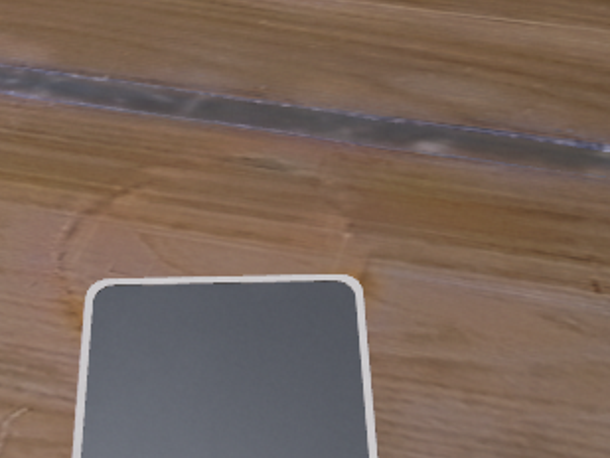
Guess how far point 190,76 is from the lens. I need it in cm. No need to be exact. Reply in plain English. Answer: The scene depth at point 190,76 is 49 centimetres.
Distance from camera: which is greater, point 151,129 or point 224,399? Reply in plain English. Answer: In terms of distance to the camera, between point 151,129 and point 224,399 the larger belongs to point 151,129.
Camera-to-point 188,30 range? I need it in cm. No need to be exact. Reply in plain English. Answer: From the lens, point 188,30 is about 52 centimetres away.
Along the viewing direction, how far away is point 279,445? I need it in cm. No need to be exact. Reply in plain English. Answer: Relative to the camera, point 279,445 sits at a depth of 25 centimetres.
